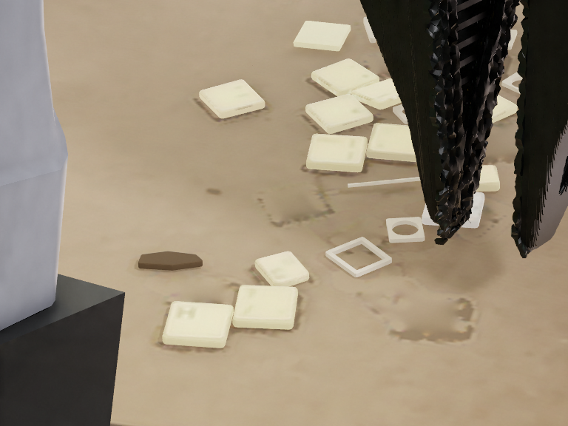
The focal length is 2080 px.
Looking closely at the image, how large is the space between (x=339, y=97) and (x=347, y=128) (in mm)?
14

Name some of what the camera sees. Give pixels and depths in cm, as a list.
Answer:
- small brown chip (151, 259): 51.1 cm
- loose keycap (336, 156): 55.0 cm

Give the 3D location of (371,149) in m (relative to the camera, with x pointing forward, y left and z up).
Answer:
(0.552, -0.023, 0.017)

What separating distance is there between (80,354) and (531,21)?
0.222 meters

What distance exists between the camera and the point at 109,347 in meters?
0.242

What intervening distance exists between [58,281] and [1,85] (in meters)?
0.032

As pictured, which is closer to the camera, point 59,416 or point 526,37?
point 59,416

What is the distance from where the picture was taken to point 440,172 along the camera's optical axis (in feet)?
1.561

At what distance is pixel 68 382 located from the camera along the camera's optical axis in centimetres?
23.5

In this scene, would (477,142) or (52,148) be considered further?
(477,142)

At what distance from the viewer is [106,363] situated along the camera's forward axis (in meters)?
0.242

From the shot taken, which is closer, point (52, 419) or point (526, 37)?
point (52, 419)

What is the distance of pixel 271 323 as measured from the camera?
1.599 feet

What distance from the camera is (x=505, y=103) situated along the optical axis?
1.872 ft

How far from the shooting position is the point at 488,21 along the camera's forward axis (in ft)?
1.611

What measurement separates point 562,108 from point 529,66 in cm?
1.2

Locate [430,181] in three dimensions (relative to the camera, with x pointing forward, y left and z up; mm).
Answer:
(480, -34, 7)

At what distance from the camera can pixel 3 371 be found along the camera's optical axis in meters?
0.221
